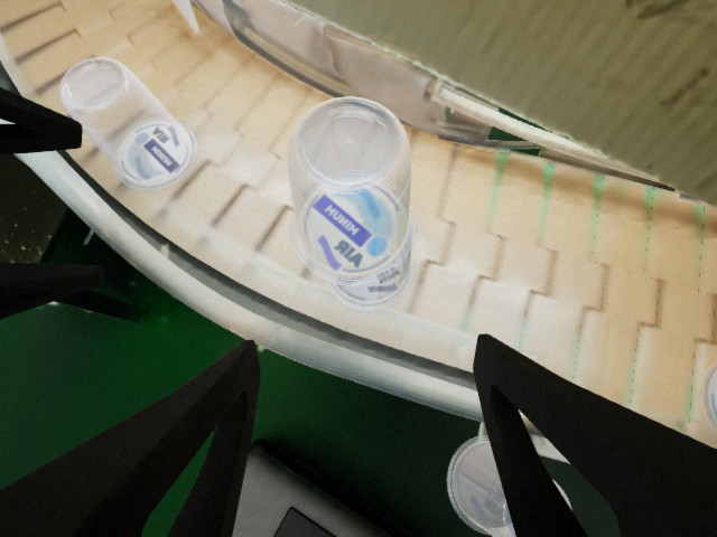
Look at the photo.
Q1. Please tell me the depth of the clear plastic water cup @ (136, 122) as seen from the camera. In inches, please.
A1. ~10.0 inches

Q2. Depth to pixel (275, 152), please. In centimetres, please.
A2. ~31.5 centimetres

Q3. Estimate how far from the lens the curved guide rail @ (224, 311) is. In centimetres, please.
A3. ~22.5 centimetres

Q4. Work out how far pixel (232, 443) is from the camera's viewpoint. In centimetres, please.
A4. ~9.8 centimetres

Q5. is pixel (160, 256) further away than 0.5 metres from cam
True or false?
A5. false

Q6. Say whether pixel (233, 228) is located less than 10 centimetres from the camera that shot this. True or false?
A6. false

